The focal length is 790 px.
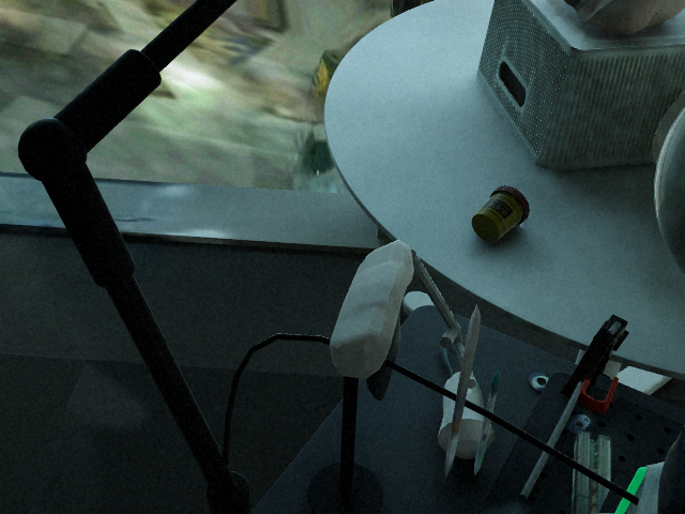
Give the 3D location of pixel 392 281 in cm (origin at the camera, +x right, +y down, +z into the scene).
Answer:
(3.1, 1.5, 49.6)

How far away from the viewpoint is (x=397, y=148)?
3.437ft

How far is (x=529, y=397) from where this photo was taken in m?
0.730

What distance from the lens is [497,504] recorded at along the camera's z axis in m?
0.617

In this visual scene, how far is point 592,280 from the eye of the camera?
859 millimetres

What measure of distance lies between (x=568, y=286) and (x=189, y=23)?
0.537m

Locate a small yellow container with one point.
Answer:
(504, 199)

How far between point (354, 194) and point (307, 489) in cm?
41.9

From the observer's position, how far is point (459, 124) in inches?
43.18

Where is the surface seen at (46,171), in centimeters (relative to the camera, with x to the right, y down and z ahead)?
(-15.7, -4.5, 42.1)

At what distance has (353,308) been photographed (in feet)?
1.617

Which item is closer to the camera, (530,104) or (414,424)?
(414,424)

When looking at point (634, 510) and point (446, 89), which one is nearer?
point (634, 510)

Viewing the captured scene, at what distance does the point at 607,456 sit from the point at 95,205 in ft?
1.455

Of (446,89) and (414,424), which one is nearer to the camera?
(414,424)

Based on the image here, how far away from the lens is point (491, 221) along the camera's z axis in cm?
87.7

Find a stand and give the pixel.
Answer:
[331,487]

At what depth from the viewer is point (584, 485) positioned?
2.023 feet

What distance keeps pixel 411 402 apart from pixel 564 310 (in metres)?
0.210
